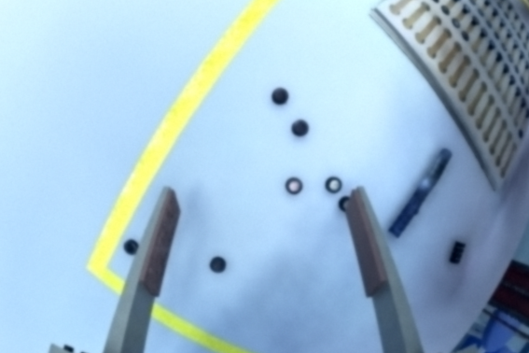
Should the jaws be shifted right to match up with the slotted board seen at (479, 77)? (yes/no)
Yes.
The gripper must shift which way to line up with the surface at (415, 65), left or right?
right
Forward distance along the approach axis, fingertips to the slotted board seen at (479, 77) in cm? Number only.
9.0
